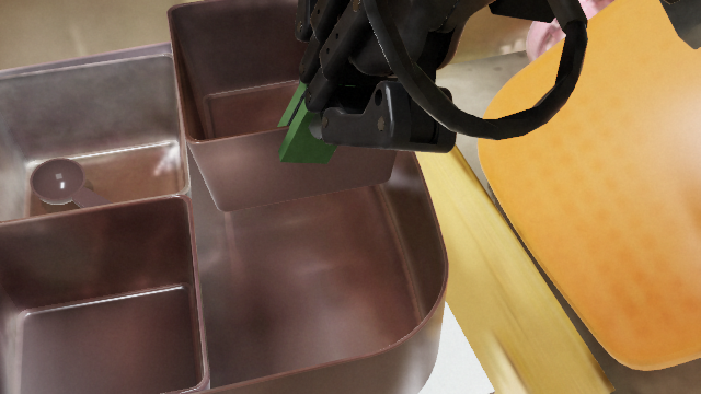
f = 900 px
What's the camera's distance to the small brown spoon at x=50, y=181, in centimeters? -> 47.3 cm
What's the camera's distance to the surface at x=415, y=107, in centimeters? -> 30.5 cm
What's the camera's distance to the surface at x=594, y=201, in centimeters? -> 51.4 cm
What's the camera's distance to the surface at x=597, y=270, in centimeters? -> 50.0 cm
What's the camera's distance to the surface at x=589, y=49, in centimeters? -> 55.0 cm
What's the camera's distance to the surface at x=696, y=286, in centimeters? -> 47.2 cm
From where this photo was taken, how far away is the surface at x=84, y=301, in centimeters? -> 42.8 cm
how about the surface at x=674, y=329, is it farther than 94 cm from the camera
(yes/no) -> No
